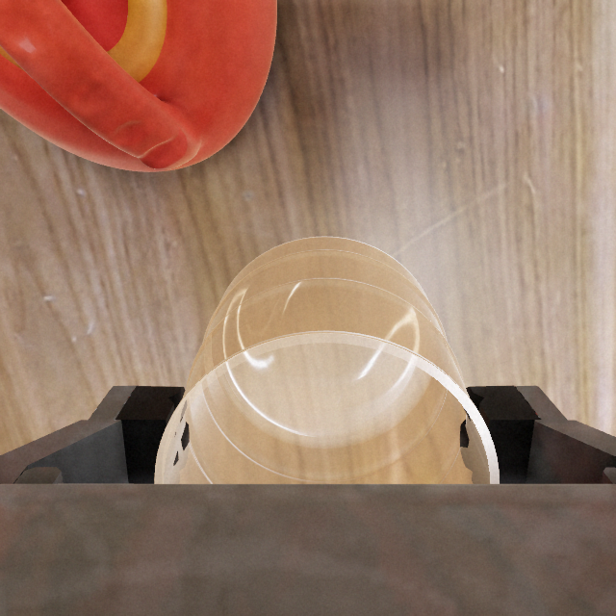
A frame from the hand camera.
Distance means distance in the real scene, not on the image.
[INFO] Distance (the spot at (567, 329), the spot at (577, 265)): 0.031 m
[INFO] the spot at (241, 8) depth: 0.184 m
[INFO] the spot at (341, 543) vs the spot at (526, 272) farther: the spot at (526, 272)
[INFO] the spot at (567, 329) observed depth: 0.272 m
